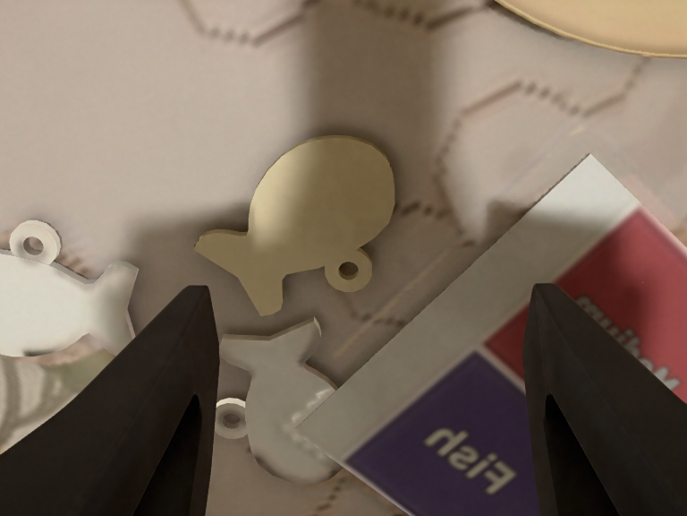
The pale yellow fish-shaped tag @ column 335, row 208 lies at roughly 0.15 metres from the camera.
Looking at the white fish tag @ column 286, row 388 and the spot at pixel column 600, row 359, the one further back is the white fish tag @ column 286, row 388.
In terms of distance to the camera, between the spot at pixel column 65, row 291 and the spot at pixel column 677, row 438 the larger belongs to the spot at pixel column 65, row 291.
In this image, the depth of the spot at pixel column 223, row 403 is roughly 0.17 metres.
From the lens, the spot at pixel column 278, row 164 is about 0.15 metres away.
From where the picture was taken, the spot at pixel column 637, row 274 is about 0.16 metres away.
The spot at pixel column 605, row 434 has a depth from the camera of 0.08 metres.
